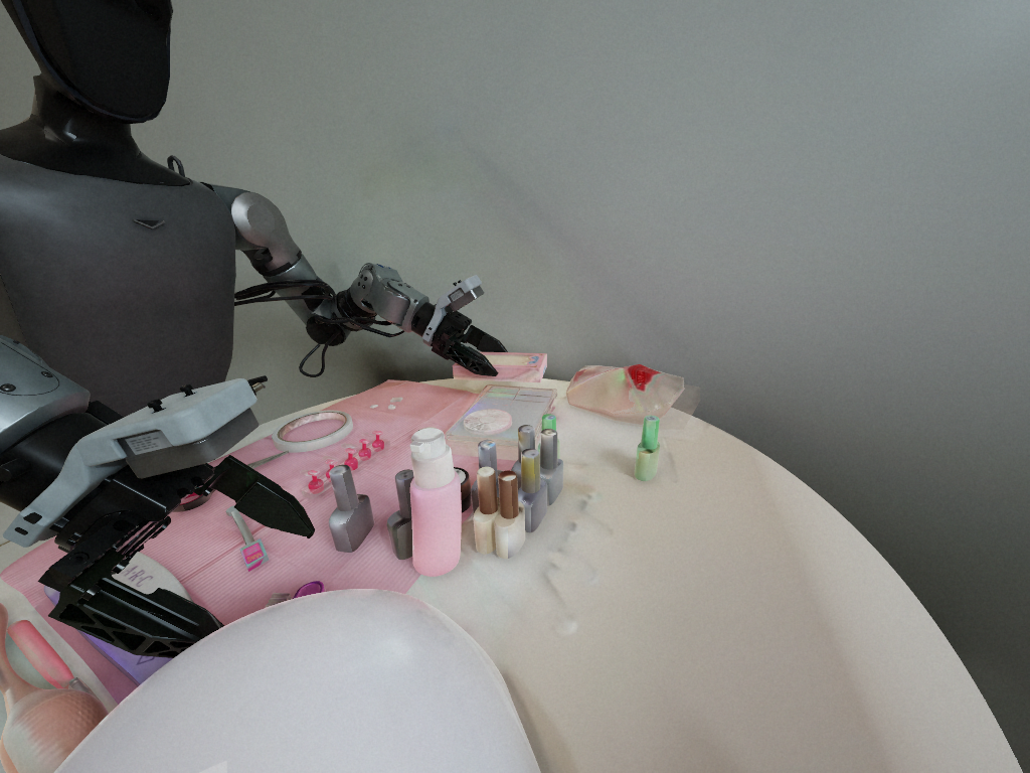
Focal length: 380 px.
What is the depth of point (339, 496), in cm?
30.6
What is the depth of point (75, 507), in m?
0.183
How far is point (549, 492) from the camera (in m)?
0.352
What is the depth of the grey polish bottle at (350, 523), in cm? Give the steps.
Physical size ≈ 4.0 cm
Edges: (330, 530), (374, 517)
Size in the image = sqrt((374 - 330)^2 + (530 - 517)^2) = 46 px
Distance = focal length * physical size / size in the image = 380 * 4.0 / 46 = 33.0 cm
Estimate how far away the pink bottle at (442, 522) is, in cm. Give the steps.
Physical size ≈ 3.4 cm
Edges: (412, 524), (460, 522)
Size in the image = sqrt((460 - 412)^2 + (524 - 522)^2) = 48 px
Distance = focal length * physical size / size in the image = 380 * 3.4 / 48 = 26.9 cm
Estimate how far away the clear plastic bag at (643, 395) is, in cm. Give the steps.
Physical size ≈ 18.0 cm
Edges: (568, 386), (698, 403)
Size in the image = sqrt((698 - 568)^2 + (403 - 386)^2) = 131 px
Distance = focal length * physical size / size in the image = 380 * 18.0 / 131 = 52.2 cm
